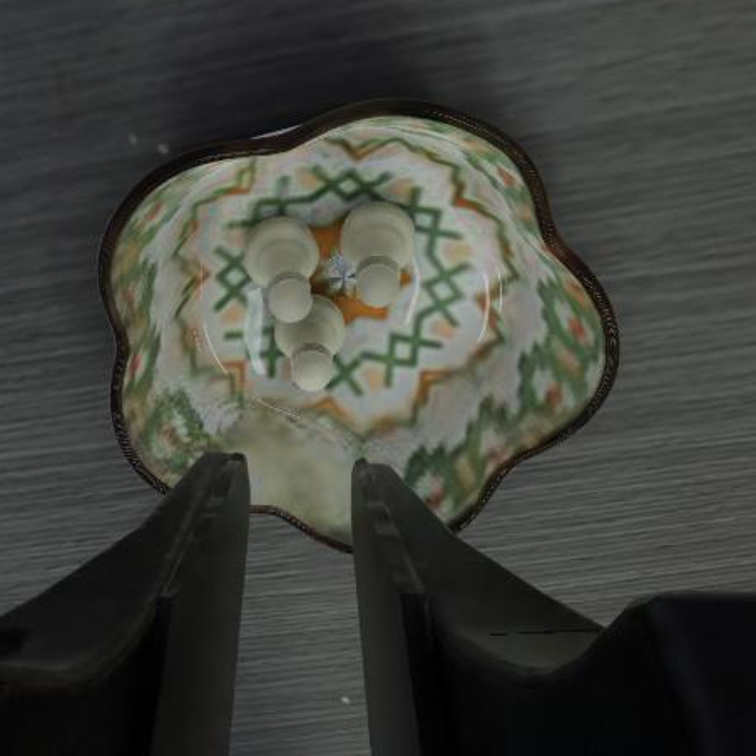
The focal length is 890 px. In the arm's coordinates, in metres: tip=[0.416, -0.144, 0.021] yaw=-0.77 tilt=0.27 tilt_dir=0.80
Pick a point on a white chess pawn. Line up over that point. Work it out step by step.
White chess pawn: at (285, 250)
Spot straight below the gripper: (304, 279)
Gap right in the picture ≈ -0.003 m
Gap up in the picture ≈ 0.009 m
Picture right, in the arm's axes = (cos(yaw), sin(yaw)) = (cos(-0.77), sin(-0.77)) = (0.718, -0.696)
Picture up, in the arm's axes = (-sin(yaw), cos(yaw)) = (0.696, 0.718)
Move = gap right × picture right + gap up × picture up = -0.003 × (0.718, -0.696) + 0.009 × (0.696, 0.718) = (0.004, 0.009) m
New position = tip + move = (0.416, -0.144) + (0.004, 0.009) = (0.420, -0.135) m
Distance to move = √(0.004² + 0.009²) = 0.010 m
Already lined up (within 0.02 m)? 0.010 < 0.02, so yes
